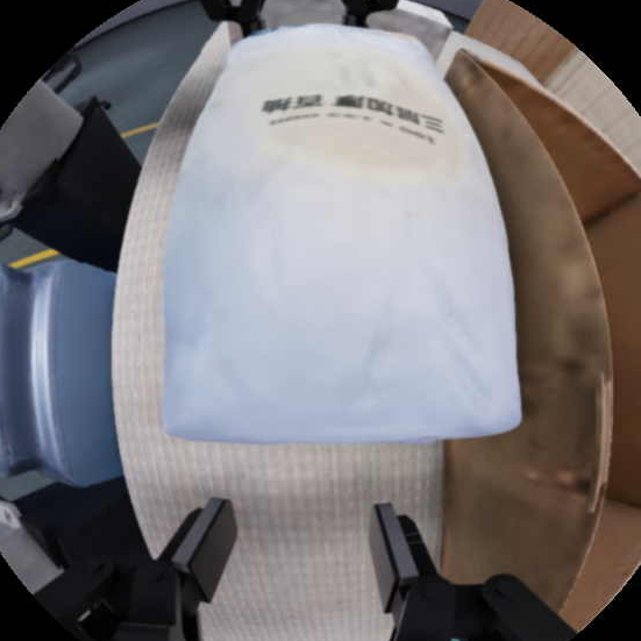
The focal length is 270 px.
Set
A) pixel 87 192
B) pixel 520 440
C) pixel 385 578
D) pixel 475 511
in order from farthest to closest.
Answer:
pixel 87 192
pixel 475 511
pixel 520 440
pixel 385 578

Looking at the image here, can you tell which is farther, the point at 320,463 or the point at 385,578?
the point at 320,463

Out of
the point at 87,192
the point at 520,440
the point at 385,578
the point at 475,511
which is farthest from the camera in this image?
the point at 87,192

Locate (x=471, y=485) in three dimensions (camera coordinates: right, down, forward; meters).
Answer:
(0.084, 0.090, 0.111)

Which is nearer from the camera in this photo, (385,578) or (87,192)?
(385,578)

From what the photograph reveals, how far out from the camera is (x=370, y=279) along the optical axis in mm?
63

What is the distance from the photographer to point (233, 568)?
12.0 centimetres

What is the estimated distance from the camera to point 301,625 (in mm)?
110

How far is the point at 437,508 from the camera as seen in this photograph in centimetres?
13.9

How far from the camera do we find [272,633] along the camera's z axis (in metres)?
0.106

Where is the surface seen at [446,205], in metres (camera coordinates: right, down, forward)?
(0.035, -0.033, 0.065)

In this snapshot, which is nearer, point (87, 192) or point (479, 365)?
point (479, 365)

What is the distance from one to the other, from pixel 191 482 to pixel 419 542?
0.137 m

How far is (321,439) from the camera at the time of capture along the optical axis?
6.0 cm

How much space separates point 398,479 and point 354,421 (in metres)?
0.117

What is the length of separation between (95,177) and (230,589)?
0.454 m

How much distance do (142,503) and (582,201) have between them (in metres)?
0.449

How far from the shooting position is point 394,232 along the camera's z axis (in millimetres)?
63

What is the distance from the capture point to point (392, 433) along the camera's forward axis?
6.0 centimetres

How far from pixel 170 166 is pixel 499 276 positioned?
0.750 ft

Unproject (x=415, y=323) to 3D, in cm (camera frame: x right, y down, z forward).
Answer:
(2.4, 0.1, 6.4)

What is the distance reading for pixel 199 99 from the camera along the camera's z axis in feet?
0.606

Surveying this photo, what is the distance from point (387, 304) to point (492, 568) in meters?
0.154
